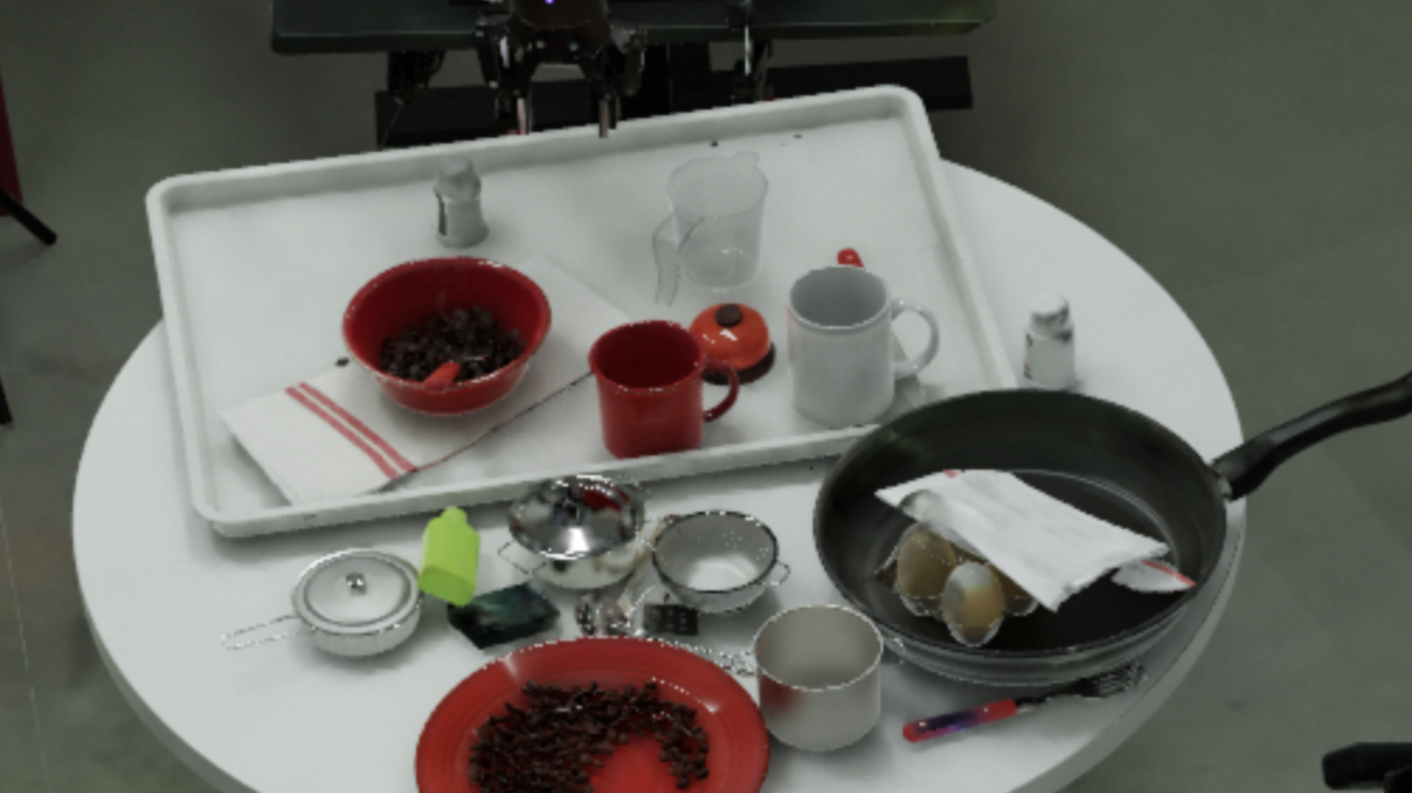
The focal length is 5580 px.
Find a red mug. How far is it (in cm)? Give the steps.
Pixel: (634, 426)
Endpoints: (596, 397), (736, 373)
Span in pixels = sqrt((736 - 596)**2 + (397 - 373)**2) = 142 px
Physical span ~ 11.2 cm
Depth = focal length * physical span / span in pixels = 5580 * 11.2 / 142 = 440.1 cm
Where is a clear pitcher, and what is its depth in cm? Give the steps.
Pixel: (715, 184)
Endpoints: (710, 155), (710, 291)
Span in pixels = 291 - 155 = 136 px
Physical span ~ 10.9 cm
Depth = focal length * physical span / span in pixels = 5580 * 10.9 / 136 = 447.2 cm
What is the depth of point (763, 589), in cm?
418.6
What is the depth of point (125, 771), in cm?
518.4
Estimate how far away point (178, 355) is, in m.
4.399
